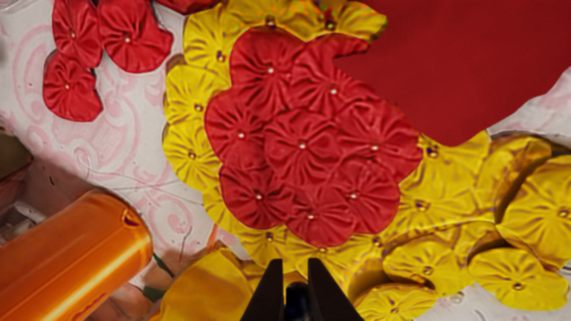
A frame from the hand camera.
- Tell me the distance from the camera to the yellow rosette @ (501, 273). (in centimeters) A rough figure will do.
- 23 centimetres
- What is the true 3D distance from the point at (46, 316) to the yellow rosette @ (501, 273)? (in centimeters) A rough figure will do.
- 29 centimetres
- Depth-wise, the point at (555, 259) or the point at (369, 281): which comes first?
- the point at (555, 259)
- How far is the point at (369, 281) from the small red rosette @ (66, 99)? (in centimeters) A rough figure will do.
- 26 centimetres
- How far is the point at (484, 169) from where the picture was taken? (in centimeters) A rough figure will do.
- 21 centimetres
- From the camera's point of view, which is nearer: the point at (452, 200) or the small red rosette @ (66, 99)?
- the point at (452, 200)
